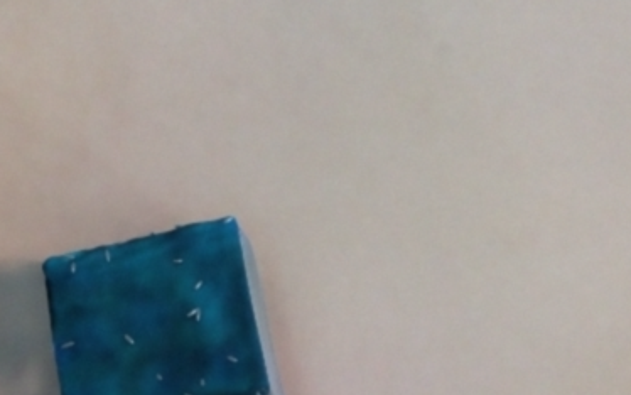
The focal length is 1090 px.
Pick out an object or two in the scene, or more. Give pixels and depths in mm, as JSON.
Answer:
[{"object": "blue cube", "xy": [172, 313], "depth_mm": 320}]

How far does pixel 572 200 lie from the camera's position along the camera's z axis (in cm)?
38.6

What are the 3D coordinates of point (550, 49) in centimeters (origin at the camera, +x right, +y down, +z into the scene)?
(9.0, -5.6, 40.9)

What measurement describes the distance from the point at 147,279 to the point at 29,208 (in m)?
0.096

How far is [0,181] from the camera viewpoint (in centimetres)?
40.6

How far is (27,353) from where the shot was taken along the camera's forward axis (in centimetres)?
38.1

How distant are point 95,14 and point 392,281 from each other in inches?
6.22

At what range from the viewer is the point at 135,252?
327mm

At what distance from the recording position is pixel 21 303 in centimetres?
38.8

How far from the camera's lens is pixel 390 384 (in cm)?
36.8

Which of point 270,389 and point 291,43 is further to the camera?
point 291,43

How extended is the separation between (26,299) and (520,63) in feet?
0.654

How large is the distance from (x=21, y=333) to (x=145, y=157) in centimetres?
7.6

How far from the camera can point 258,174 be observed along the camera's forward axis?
0.399 meters

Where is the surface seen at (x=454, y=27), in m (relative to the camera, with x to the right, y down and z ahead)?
(0.053, -0.065, 0.415)

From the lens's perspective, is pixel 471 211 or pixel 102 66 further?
pixel 102 66

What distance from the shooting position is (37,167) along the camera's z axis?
40.6 cm

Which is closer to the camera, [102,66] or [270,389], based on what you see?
[270,389]
